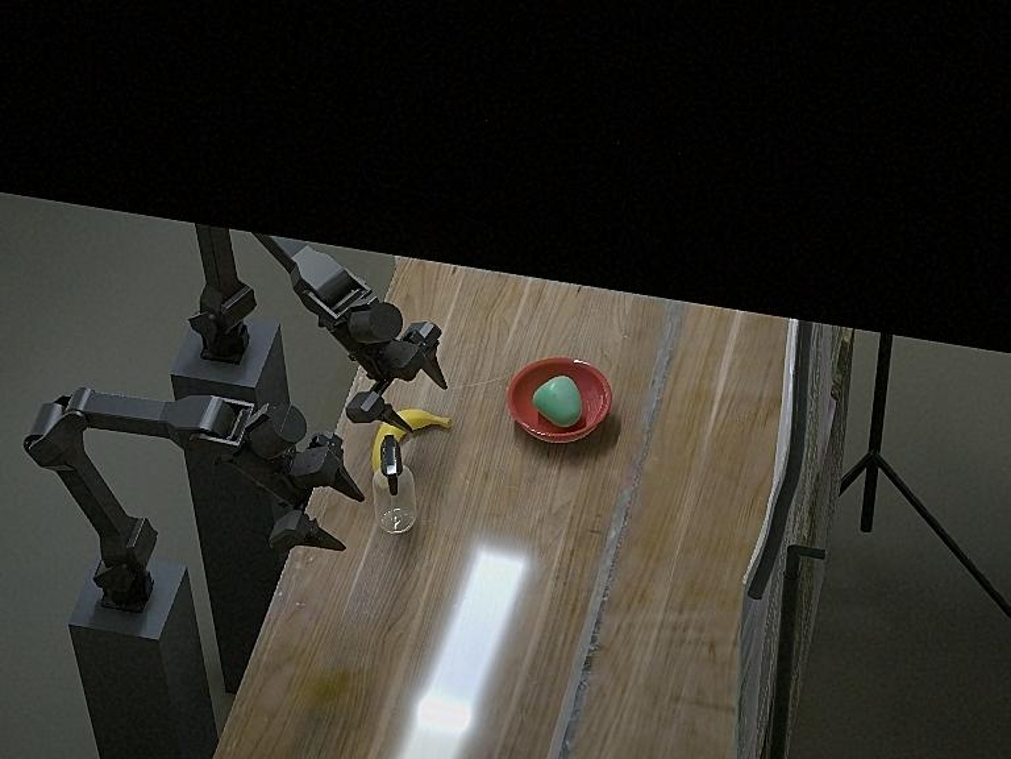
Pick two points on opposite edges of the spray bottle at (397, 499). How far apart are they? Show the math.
Actual span ≈ 6.3 cm
Endpoints: (374, 502), (415, 497)
Span in pixels = √((415 − 374)² + (502 − 497)²) = 41 px
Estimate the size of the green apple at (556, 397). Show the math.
Actual span ≈ 7.8 cm
Endpoints: (543, 384), (579, 420)
Span in pixels = √((579 − 543)² + (420 − 384)²) = 51 px
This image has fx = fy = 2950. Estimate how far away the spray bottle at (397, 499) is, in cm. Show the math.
Depth = focal length × actual span ÷ span in pixels = 2950 × 6.3 ÷ 41 = 453.3 cm
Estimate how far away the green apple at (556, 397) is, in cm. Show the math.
Depth = focal length × actual span ÷ span in pixels = 2950 × 7.8 ÷ 51 = 451.2 cm
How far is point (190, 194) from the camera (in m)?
2.686
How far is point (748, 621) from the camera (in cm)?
329.6
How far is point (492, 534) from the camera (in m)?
4.421
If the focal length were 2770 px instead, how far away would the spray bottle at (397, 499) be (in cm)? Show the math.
Depth = focal length × actual span ÷ span in pixels = 2770 × 6.3 ÷ 41 = 425.6 cm
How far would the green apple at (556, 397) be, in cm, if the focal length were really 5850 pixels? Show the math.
Depth = focal length × actual span ÷ span in pixels = 5850 × 7.8 ÷ 51 = 894.7 cm
